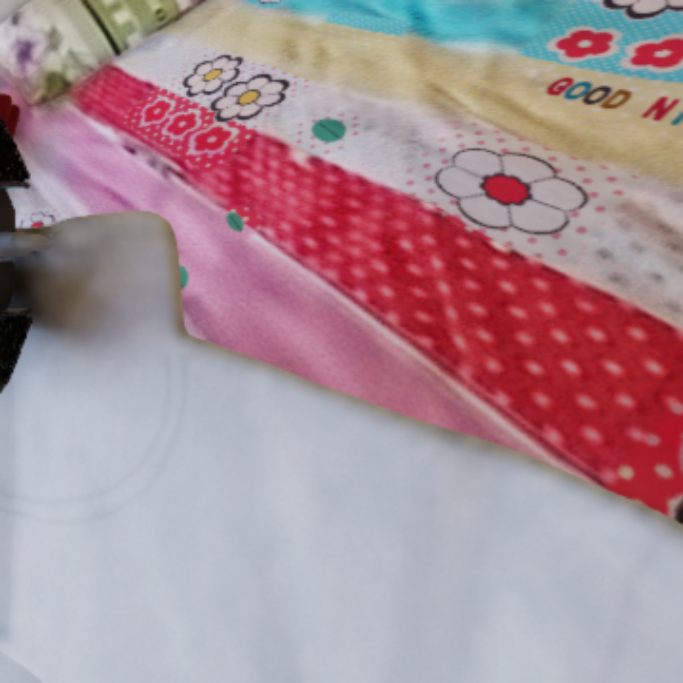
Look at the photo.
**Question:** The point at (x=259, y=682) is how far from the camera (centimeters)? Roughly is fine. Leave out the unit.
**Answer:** 15

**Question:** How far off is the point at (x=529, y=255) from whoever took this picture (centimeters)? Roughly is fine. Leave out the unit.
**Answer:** 41

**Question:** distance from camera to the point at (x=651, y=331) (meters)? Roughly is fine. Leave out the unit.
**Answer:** 0.36

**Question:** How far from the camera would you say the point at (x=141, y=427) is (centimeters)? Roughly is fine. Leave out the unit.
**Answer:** 16

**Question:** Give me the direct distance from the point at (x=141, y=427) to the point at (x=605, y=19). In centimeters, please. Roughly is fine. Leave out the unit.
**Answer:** 56

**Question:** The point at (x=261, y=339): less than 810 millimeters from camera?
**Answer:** Yep

